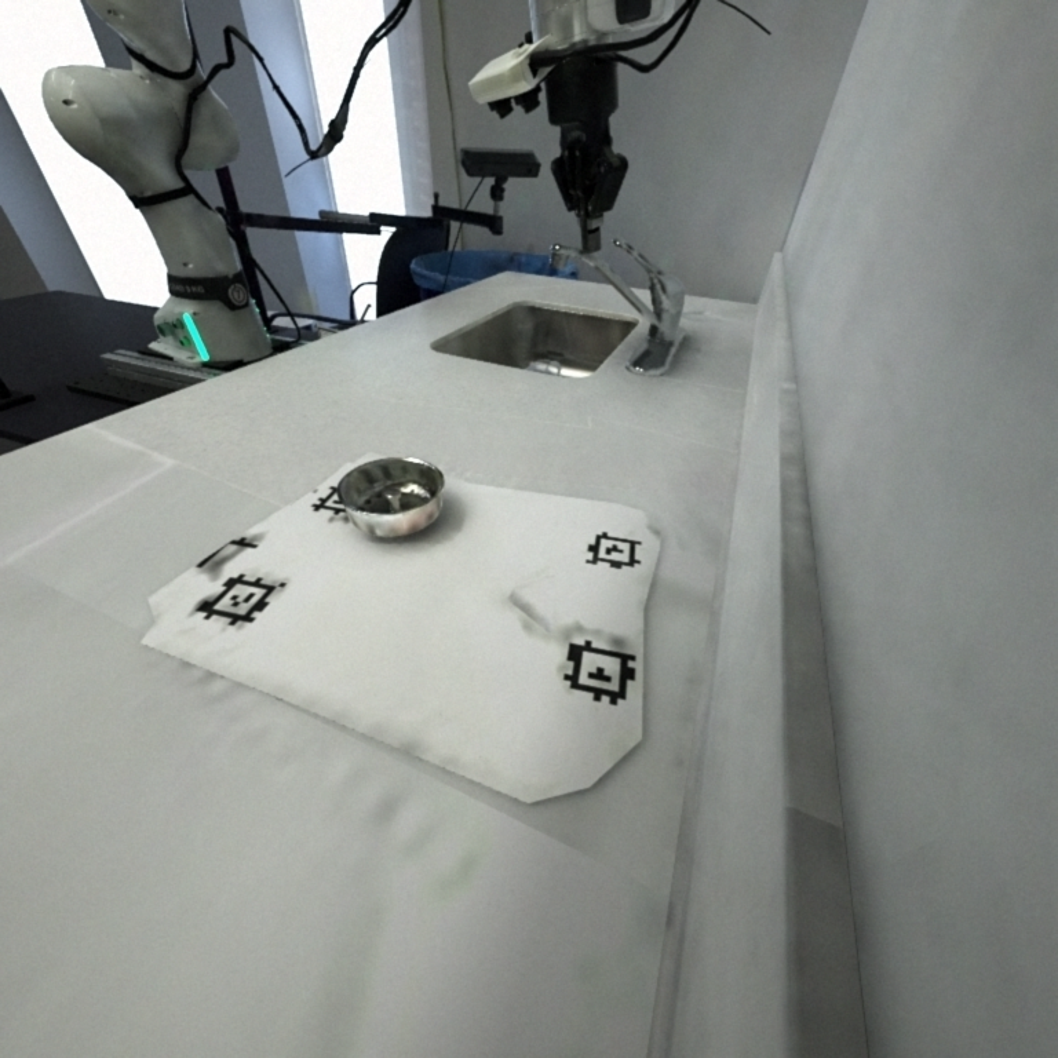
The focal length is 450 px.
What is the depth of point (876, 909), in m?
0.09
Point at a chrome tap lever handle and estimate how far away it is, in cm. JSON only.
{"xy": [674, 291], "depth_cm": 65.5}
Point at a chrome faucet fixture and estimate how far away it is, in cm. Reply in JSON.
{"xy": [645, 353], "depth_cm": 66.7}
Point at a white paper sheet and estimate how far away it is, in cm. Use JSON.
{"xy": [528, 667], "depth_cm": 26.0}
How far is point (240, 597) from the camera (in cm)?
29.1
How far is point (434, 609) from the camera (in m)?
0.29
